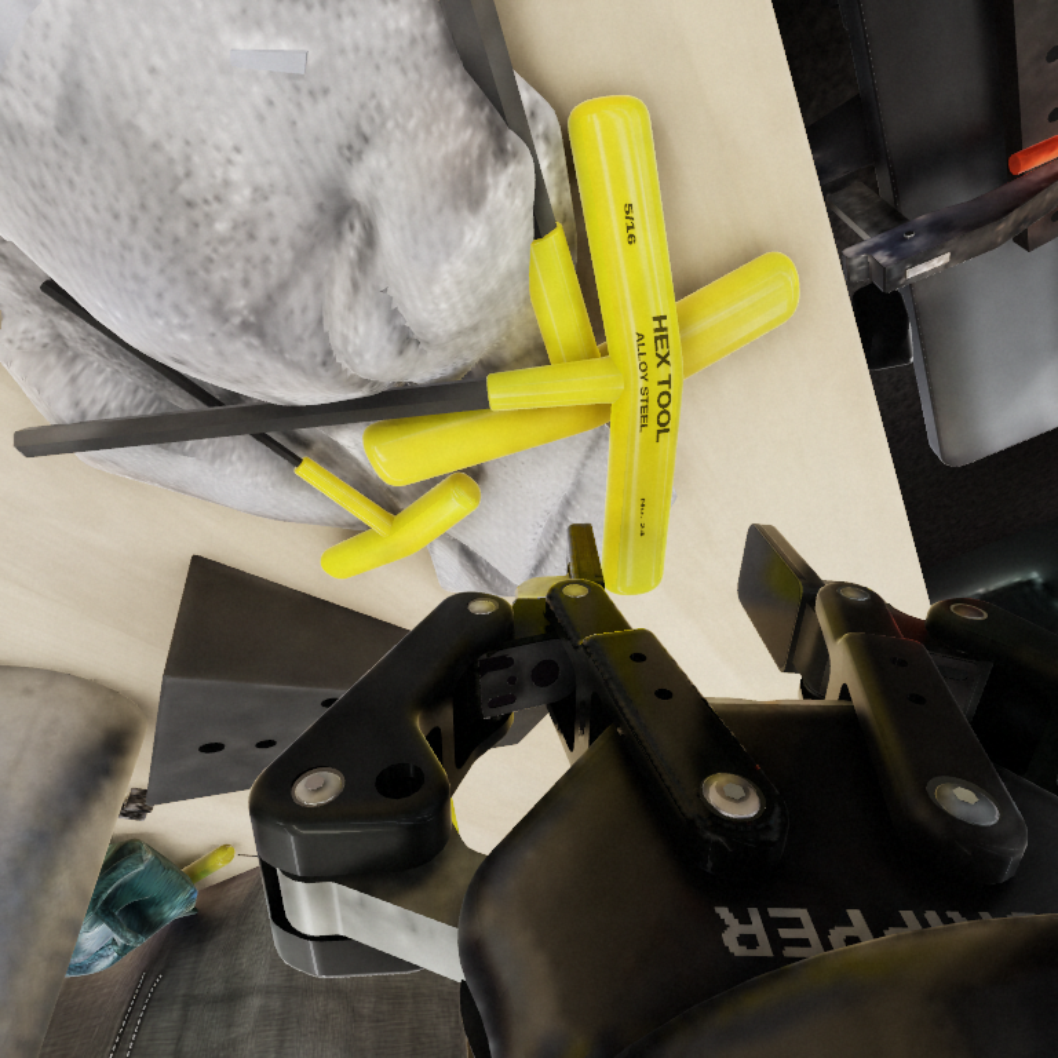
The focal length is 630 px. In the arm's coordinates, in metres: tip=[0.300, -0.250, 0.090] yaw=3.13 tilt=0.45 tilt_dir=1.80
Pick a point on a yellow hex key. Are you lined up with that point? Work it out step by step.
Yellow hex key: pixel (371, 553)
Where the gripper would land: (654, 523)
Offset right in the picture ≈ -0.090 m
Offset up in the picture ≈ -0.048 m
Picture right, in the arm's axes = (cos(yaw), sin(yaw)) = (cos(3.13), sin(3.13)) = (-1.000, 0.012)
Picture up, in the arm's axes = (-sin(yaw), cos(yaw)) = (-0.012, -1.000)
Move = offset right × picture right + offset up × picture up = -0.090 × (-1.000, 0.012) + (-0.048) × (-0.012, -1.000) = (0.091, 0.047) m
Goal = tip + move = (0.300, -0.250) + (0.091, 0.047) = (0.391, -0.203) m
Length of the move = √(0.091² + 0.047²) = 0.102 m
Lined up (within 0.02 m)? 0.102 ≥ 0.02, so no
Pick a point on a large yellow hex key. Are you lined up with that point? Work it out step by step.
Large yellow hex key: pixel (576, 340)
Where the gripper would land: (654, 523)
Offset right in the picture ≈ -0.019 m
Offset up in the picture ≈ 0.039 m
Picture right, in the arm's axes = (cos(yaw), sin(yaw)) = (cos(3.13), sin(3.13)) = (-1.000, 0.012)
Picture up, in the arm's axes = (-sin(yaw), cos(yaw)) = (-0.012, -1.000)
Move = offset right × picture right + offset up × picture up = -0.019 × (-1.000, 0.012) + 0.039 × (-0.012, -1.000) = (0.019, -0.039) m
Goal = tip + move = (0.300, -0.250) + (0.019, -0.039) = (0.319, -0.289) m
Length of the move = √(0.019² + (-0.039)²) = 0.043 m
Lined up (within 0.02 m)? 0.043 ≥ 0.02, so no
